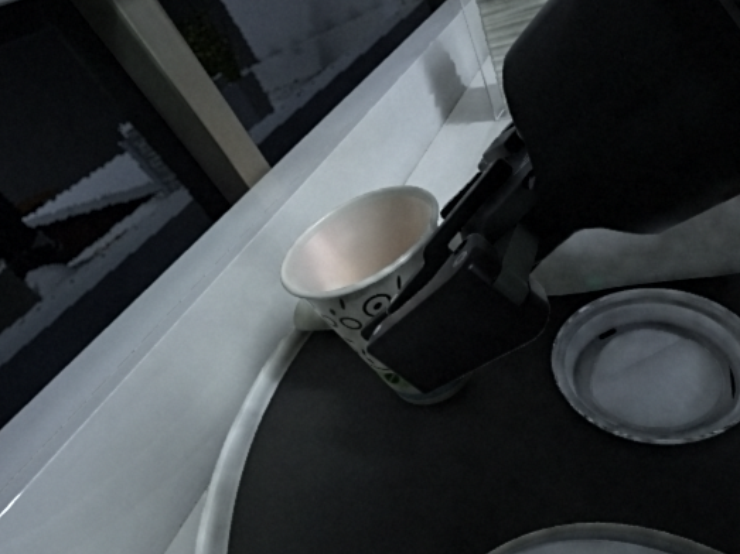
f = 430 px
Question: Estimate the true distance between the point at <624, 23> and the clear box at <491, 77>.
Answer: 52.3 centimeters

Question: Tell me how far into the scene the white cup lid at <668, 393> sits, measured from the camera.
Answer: 19.3 centimeters

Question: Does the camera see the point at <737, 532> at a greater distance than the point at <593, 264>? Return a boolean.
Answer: false

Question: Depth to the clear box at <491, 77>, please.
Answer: 54.8 centimeters

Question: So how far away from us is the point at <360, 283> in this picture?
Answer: 18.9 centimeters

